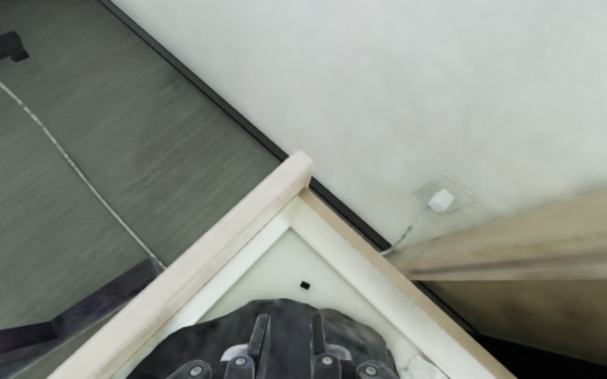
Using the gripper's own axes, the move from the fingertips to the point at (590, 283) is 348 mm to the right, 43 mm down and 148 mm forward.
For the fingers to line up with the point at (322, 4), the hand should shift 35 mm to the right.
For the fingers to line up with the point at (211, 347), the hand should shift 79 mm to the left.
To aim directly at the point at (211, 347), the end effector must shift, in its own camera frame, down.
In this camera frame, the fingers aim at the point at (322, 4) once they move up.
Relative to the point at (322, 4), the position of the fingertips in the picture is lower.
